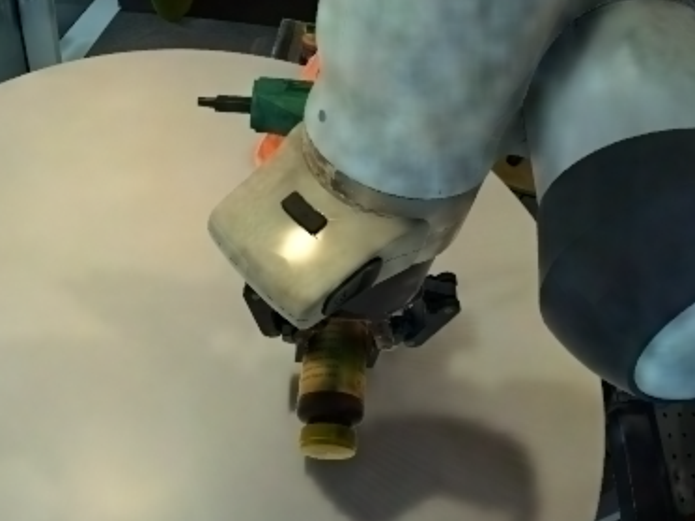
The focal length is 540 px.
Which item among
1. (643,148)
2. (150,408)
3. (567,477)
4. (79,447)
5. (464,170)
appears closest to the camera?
(643,148)

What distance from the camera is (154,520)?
34.7cm

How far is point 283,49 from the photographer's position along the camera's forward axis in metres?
2.121

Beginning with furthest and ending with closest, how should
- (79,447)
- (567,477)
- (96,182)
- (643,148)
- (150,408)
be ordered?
(96,182) → (567,477) → (150,408) → (79,447) → (643,148)

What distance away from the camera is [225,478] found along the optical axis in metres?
0.380

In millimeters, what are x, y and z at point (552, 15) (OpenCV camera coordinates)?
(70, -78, 155)

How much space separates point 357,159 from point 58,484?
33.8 centimetres

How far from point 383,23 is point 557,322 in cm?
10.4

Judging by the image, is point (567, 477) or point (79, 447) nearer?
point (79, 447)

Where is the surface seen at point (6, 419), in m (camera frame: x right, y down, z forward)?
(-0.274, 0.137, 0.362)

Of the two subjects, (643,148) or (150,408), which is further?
(150,408)

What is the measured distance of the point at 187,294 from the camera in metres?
0.477

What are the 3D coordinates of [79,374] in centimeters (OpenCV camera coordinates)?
(-22.2, 10.0, 40.4)

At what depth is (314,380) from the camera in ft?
1.213

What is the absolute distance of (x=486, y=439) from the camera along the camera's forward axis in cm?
44.1

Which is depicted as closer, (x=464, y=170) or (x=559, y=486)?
(x=464, y=170)

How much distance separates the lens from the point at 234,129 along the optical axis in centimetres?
63.4

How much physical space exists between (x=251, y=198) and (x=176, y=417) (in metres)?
0.256

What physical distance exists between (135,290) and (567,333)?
0.412 meters

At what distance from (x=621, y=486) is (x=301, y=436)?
0.375m

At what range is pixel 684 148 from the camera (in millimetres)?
109

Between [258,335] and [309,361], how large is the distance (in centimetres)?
9.7

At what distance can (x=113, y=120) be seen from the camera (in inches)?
23.95
